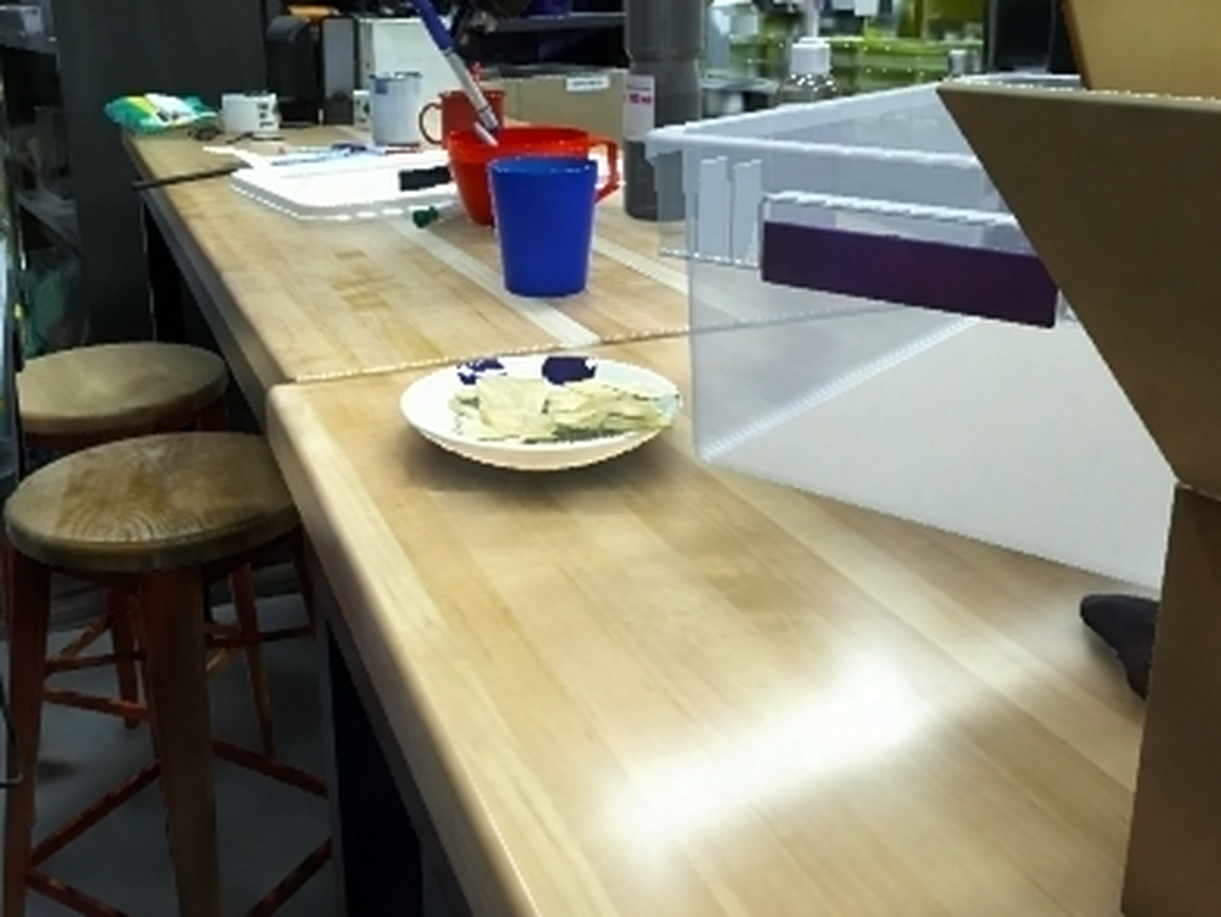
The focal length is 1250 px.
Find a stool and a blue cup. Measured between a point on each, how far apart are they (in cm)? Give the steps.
Stool: pixel (64, 517), depth: about 127.9 cm
Blue cup: pixel (536, 239), depth: about 89.6 cm
Offset across the image: about 53.7 cm
Depth offset = 127.9 - 89.6 = 38.3 cm
Straight-line distance = sqrt(offset across the image^2 + depth offset^2) = sqrt(53.7^2 + 38.3^2) = 66.0 cm
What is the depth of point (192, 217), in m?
1.261
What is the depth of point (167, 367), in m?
1.786
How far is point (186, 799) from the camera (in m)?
1.256
